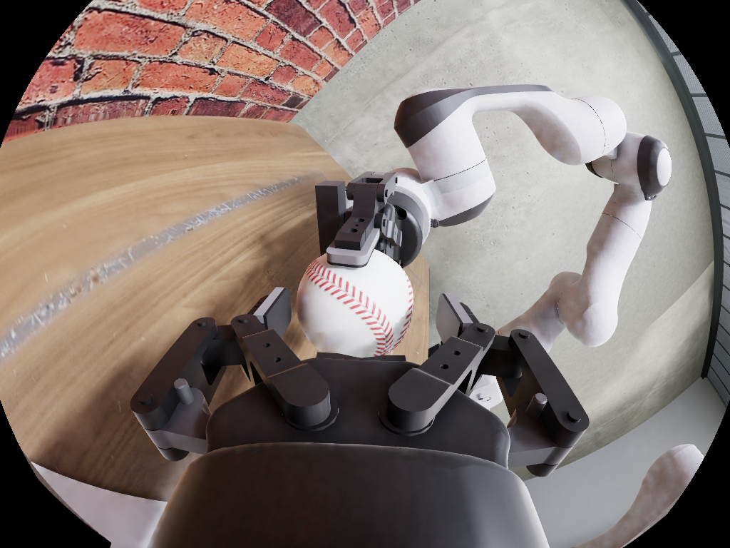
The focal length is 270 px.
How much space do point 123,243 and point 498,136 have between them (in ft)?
3.285

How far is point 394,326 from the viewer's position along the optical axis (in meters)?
0.141

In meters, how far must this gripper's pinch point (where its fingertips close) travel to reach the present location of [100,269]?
0.252

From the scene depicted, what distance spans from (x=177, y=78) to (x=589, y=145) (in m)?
0.676

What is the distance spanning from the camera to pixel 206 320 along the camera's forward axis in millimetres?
98

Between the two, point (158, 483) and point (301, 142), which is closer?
point (158, 483)

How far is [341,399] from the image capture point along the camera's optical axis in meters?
0.068

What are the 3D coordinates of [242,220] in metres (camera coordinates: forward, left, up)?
(0.365, 0.185, 0.080)

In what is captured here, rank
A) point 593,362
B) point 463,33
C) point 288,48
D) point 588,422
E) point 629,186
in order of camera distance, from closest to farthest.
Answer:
point 588,422
point 629,186
point 288,48
point 463,33
point 593,362

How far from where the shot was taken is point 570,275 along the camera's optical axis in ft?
1.566

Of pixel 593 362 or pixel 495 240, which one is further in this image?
pixel 593 362

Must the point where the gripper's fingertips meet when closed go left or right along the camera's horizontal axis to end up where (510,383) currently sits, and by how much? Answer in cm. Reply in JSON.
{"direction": "right", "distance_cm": 6.3}

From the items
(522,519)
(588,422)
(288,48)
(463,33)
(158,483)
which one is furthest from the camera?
(463,33)

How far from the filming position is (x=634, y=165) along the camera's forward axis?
258mm

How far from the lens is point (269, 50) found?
1.328 ft

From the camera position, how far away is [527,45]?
55.7 cm

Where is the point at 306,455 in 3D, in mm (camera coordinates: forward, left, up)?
(26, 7, -22)

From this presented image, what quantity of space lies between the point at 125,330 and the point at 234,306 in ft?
0.427

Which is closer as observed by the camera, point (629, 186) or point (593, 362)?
point (629, 186)

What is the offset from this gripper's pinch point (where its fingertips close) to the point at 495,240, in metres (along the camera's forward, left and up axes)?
(0.758, -0.492, 0.144)

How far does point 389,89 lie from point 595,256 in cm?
79.5

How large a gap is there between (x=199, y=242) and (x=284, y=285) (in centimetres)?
13.2

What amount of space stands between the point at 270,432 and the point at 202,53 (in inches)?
21.36

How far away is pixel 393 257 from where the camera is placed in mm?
256

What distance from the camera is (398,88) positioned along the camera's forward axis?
750 mm

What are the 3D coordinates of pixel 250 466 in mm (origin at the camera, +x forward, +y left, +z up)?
(25, 14, -24)

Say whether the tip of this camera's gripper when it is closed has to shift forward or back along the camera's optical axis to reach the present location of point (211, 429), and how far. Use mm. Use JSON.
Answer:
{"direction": "back", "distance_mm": 103}
